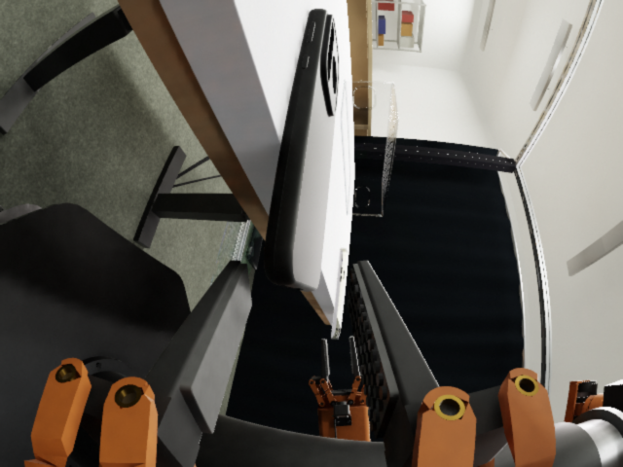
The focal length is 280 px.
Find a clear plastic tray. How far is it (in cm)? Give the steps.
Location: (373, 155)
Edge pixels: (342, 147), (395, 148)
Span in the image = sqrt((395 - 342)^2 + (148 - 147)^2) = 53 px
Actual span ≈ 7.3 cm
Distance from the camera = focal length * actual span / span in the image = 280 * 7.3 / 53 = 38.6 cm
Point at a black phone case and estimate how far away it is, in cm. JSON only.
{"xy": [311, 168], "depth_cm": 11.9}
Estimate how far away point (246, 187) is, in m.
0.15
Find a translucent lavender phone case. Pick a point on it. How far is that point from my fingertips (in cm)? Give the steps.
Where the fingertips would meet: pixel (298, 284), depth ≈ 11.1 cm
Translucent lavender phone case: pixel (340, 283), depth ≈ 42.1 cm
Forward = object depth - fingertip depth = 42.1 - 11.1 = 31.0 cm
Right of the fingertips ≈ 4.9 cm
Down from the fingertips ≈ 5.7 cm
Straight-line distance = sqrt(forward^2 + right^2 + down^2) = sqrt(31.0^2 + 4.9^2 + 5.7^2) = 31.9 cm
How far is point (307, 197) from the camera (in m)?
0.11
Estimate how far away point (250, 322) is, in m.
1.76
